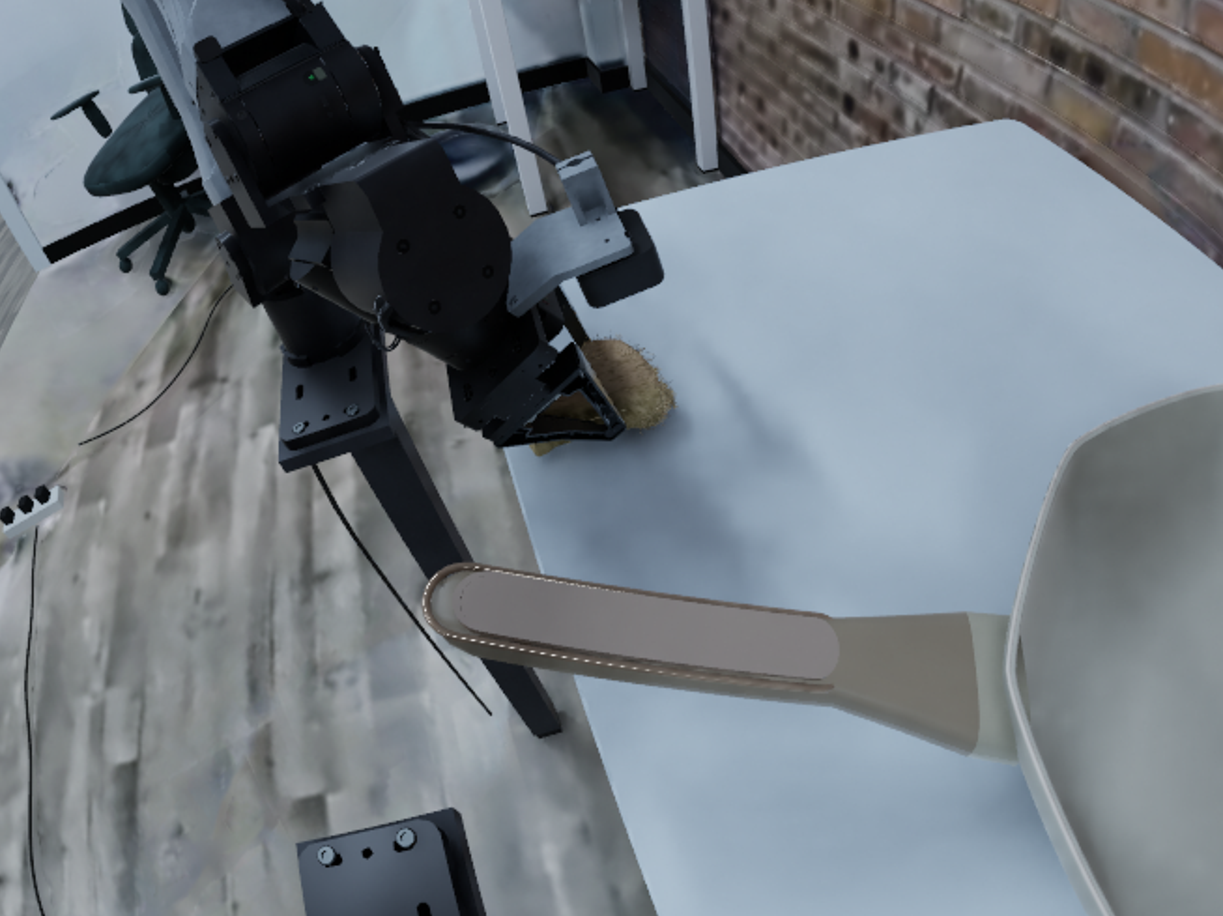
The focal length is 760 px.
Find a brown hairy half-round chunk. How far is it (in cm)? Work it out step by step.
Position in the image: (651, 402)
Edges: (609, 338), (658, 420)
Span in the image = √((658 − 609)² + (420 − 338)²) = 96 px
Real span ≈ 5.8 cm
Distance from the camera = focal length × real span ÷ span in the image = 760 × 5.8 ÷ 96 = 45.9 cm
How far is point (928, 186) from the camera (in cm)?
61.5
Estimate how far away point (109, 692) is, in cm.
117.3
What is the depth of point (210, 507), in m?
1.475
